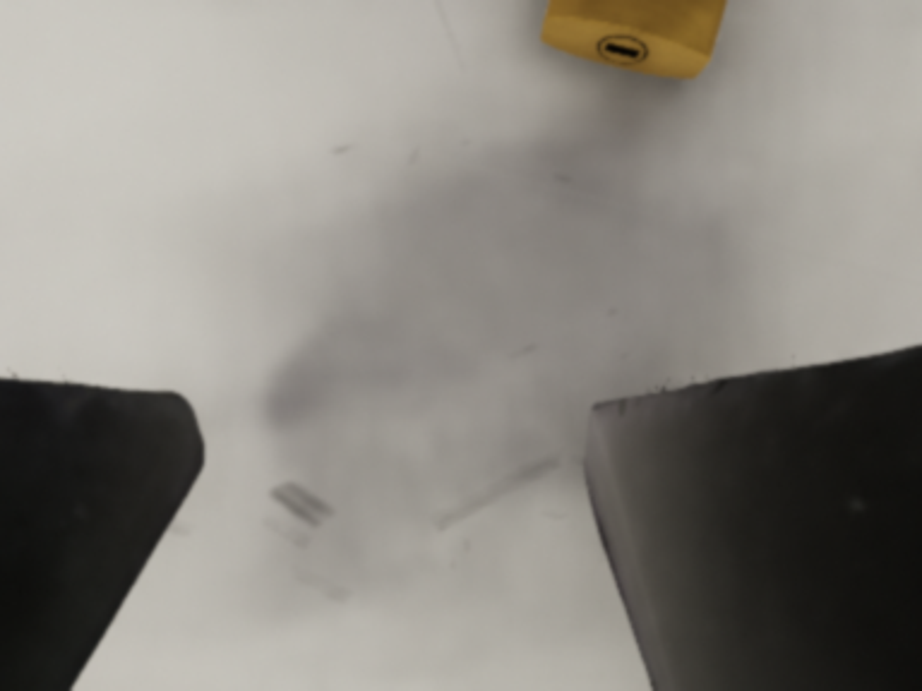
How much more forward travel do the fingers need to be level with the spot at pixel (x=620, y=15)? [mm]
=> It's 41mm.
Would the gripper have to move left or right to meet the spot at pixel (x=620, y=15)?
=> That's right.
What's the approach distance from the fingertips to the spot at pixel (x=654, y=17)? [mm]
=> About 41mm.
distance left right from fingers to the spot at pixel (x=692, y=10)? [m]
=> Approximately 0.050m right.
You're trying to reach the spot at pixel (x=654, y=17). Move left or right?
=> The spot at pixel (x=654, y=17)? right.
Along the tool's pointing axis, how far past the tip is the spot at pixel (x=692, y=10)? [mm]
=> That'd be 42mm.
